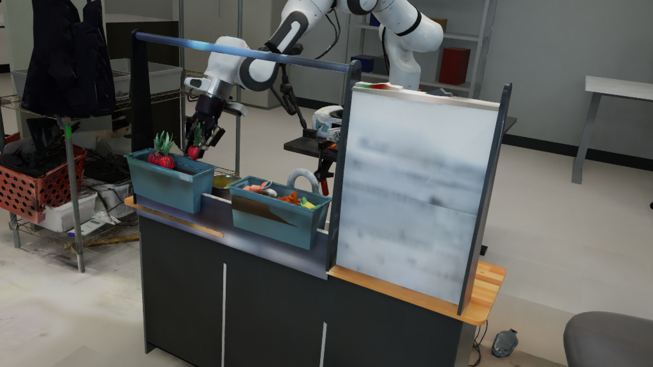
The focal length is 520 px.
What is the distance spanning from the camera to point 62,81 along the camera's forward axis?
193.1 cm

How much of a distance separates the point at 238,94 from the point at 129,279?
127.1cm

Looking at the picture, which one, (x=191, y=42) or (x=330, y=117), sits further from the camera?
(x=330, y=117)

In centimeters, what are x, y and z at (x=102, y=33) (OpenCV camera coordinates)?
(-84.7, -56.8, 197.9)

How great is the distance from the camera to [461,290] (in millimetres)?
1202

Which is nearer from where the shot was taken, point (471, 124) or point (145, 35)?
point (471, 124)

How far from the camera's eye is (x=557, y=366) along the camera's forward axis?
76.07 inches

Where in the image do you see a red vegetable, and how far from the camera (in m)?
(196,147), 1.499 m

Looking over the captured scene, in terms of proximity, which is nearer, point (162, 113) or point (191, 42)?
point (191, 42)

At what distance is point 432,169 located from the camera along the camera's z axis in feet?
3.764

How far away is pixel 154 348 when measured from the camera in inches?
72.53

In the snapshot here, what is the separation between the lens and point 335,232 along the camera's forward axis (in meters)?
1.296

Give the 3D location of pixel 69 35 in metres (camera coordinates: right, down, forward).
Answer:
(-0.931, -0.538, 1.900)

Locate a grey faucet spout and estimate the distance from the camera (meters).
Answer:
[307, 174], 1.353 meters

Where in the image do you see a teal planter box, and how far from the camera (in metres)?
(182, 184), 1.434 metres

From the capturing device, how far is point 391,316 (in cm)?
128.4

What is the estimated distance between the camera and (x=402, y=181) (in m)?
1.191

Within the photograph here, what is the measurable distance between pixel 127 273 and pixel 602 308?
6.930 feet

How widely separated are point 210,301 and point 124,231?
1.270 m

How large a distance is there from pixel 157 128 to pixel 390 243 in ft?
7.802
